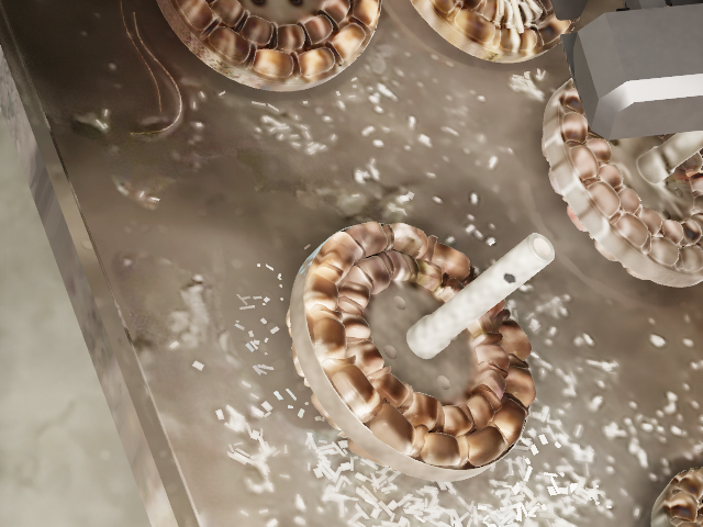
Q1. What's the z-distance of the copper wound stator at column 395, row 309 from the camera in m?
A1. Its depth is about 0.814 m.

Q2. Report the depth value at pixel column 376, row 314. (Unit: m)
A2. Somewhere near 0.803 m.

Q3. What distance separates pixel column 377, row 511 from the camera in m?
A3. Estimated at 0.797 m.

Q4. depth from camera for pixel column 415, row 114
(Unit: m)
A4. Roughly 0.962 m from the viewpoint.

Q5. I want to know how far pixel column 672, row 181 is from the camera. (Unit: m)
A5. Somewhere near 0.956 m.

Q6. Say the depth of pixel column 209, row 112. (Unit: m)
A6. Close to 0.907 m.

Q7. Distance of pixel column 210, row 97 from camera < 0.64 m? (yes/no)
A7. No.

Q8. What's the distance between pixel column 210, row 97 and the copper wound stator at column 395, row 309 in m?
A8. Around 0.182 m.

